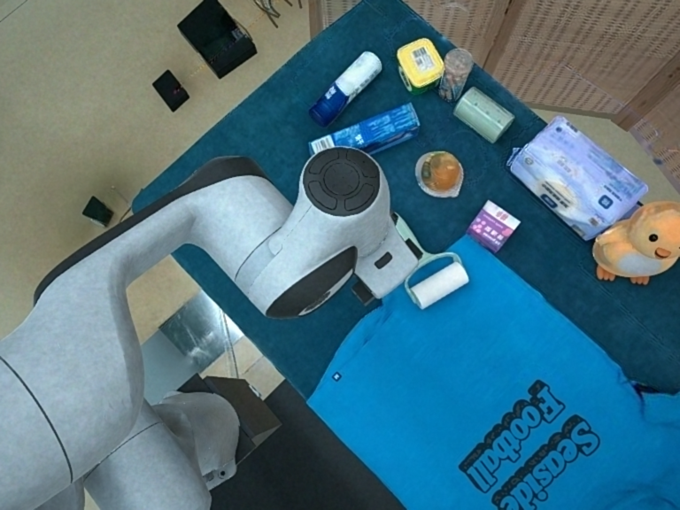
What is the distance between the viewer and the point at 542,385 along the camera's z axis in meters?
1.00

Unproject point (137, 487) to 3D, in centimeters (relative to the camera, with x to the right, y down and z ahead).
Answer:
(-22.3, 25.6, 62.4)

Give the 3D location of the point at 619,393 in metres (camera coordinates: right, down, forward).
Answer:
(0.491, 0.243, 0.996)

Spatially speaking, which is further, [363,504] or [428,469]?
[363,504]

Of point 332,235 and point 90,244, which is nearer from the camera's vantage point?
point 90,244

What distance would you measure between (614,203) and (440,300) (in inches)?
13.43

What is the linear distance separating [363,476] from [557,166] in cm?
99.9

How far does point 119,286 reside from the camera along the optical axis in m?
0.44

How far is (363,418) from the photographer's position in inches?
39.41

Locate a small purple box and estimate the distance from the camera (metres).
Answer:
(490, 233), 1.027 metres

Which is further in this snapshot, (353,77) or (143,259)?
(353,77)

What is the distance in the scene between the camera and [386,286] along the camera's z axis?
24.86 inches

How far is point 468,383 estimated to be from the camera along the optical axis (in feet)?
3.31

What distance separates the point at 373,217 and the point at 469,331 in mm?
580

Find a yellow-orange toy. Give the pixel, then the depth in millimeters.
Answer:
(659, 230), 861 millimeters

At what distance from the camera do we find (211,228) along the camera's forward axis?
539 mm

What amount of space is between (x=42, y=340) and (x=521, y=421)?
0.83m

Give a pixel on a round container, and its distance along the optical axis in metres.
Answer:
(433,173), 1.059 metres

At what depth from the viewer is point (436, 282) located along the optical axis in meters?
1.01

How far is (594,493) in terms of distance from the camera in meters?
0.96

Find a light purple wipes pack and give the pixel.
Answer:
(585, 189)
